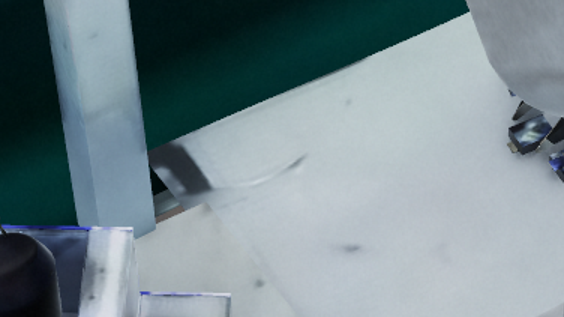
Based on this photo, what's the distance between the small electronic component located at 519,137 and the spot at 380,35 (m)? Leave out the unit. 0.15
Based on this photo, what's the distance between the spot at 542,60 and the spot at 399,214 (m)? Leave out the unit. 0.83
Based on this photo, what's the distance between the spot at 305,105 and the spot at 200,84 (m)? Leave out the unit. 0.08
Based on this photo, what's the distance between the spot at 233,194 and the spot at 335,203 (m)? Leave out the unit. 0.07
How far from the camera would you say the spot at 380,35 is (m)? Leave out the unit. 1.99
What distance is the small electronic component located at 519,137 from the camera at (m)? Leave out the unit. 1.89
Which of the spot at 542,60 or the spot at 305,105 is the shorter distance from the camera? spot at 542,60
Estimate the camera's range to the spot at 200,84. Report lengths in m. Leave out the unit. 1.96
